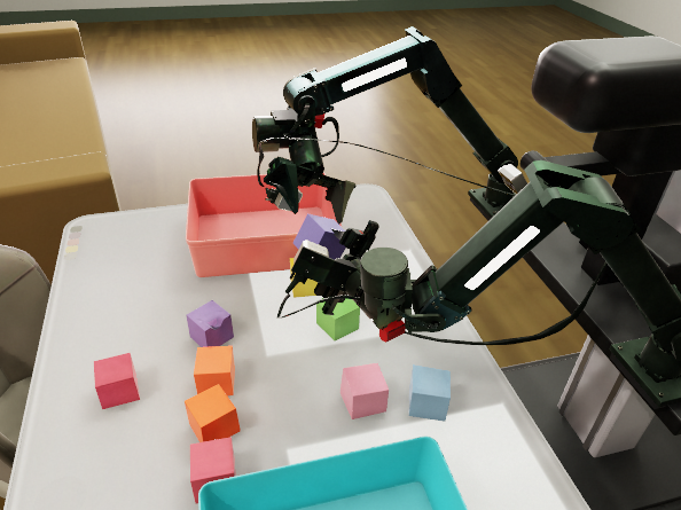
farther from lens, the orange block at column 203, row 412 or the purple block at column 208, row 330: The purple block
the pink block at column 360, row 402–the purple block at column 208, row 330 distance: 0.301 meters
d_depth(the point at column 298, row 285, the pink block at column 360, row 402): 0.232 meters
